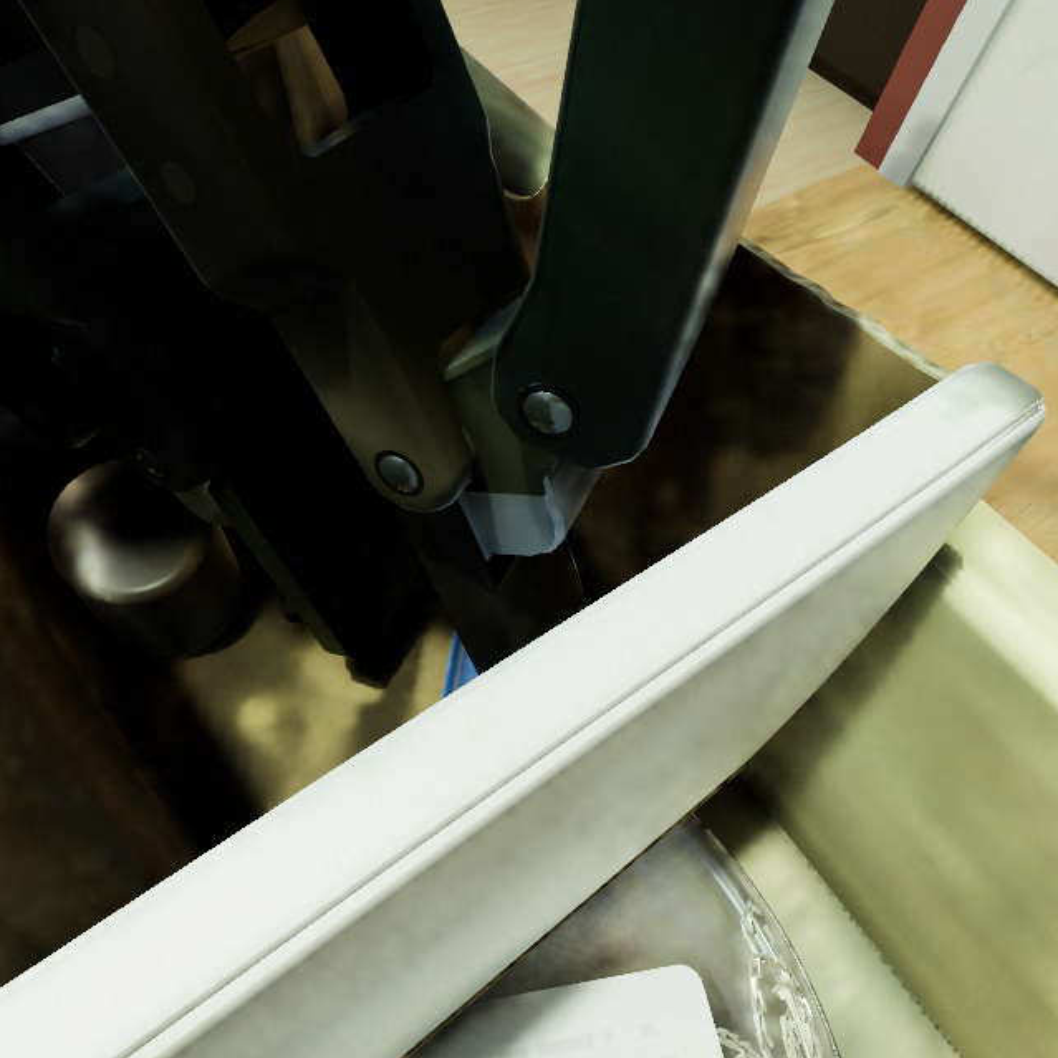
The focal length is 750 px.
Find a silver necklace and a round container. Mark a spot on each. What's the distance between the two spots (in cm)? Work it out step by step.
Silver necklace: at (808, 1024), depth ~ 11.4 cm
Round container: at (139, 524), depth ~ 12.5 cm
Offset across the image ~ 13.0 cm
Depth offset = 12.5 - 11.4 = 1.1 cm
Distance = sqrt(offset across the image**2 + depth offset**2) = sqrt(13.0**2 + 1.1**2) = 13.0 cm
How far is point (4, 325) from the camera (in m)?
0.10
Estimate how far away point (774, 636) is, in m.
0.05
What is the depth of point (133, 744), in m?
0.12
